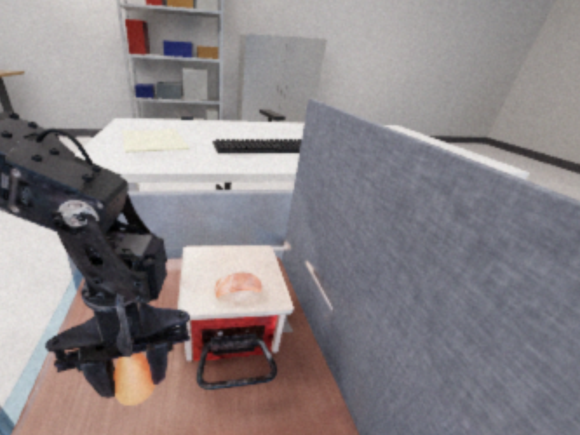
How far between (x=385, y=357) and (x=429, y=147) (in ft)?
0.677

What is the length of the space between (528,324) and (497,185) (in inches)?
3.32

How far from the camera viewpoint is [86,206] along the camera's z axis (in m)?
0.127

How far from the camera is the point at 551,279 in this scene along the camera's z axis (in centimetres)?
18.1

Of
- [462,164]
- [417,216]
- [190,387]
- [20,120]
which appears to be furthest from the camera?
[190,387]

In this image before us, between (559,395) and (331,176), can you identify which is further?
(331,176)

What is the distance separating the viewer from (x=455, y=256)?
235 millimetres

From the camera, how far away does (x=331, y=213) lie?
417 mm

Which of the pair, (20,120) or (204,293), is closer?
(20,120)

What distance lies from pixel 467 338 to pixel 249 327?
232 mm

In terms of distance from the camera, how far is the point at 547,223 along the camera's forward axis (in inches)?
7.22

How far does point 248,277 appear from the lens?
0.352 m

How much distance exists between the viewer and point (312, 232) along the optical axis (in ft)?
1.576

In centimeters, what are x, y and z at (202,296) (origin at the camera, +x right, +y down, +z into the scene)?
(-11.8, 10.3, 34.5)

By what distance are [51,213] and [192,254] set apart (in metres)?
0.299

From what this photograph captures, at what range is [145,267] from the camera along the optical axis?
0.153 metres

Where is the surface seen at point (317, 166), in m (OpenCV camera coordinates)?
(0.031, -0.075, 0.460)
